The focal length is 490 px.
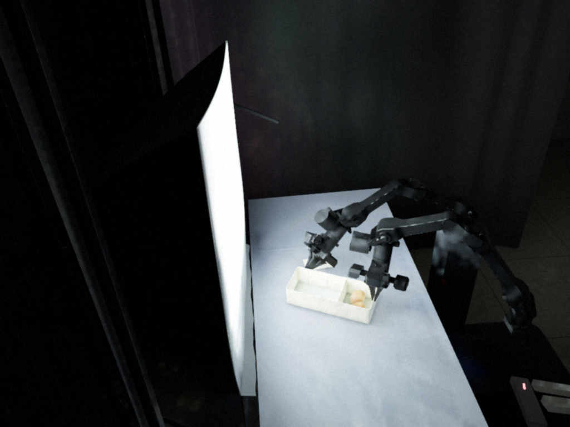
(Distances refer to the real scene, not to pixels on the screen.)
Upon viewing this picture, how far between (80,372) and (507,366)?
1.813 metres

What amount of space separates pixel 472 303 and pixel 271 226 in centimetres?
131.0

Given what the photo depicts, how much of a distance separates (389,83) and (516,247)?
136.0 cm

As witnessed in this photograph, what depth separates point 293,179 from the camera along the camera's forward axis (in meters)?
2.664

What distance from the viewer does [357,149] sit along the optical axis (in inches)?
102.67

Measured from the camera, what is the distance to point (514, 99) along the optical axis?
2.463m

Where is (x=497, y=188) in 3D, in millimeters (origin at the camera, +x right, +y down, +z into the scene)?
(1209, -141, 2763)

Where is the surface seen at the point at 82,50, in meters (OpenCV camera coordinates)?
(-0.663, -0.534, 1.595)

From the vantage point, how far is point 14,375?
1627mm

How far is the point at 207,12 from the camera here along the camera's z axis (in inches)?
78.45

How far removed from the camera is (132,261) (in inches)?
48.46

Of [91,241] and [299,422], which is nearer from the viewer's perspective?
[91,241]

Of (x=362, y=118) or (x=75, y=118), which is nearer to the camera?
(x=75, y=118)

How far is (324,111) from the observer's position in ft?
8.116

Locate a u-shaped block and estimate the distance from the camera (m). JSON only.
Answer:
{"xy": [558, 390], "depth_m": 1.681}

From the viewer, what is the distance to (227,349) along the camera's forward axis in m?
1.241

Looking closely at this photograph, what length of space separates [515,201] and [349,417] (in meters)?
2.009

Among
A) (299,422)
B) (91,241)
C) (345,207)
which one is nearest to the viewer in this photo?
(91,241)

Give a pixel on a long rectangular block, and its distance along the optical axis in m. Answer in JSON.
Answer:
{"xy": [520, 390], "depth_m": 1.682}
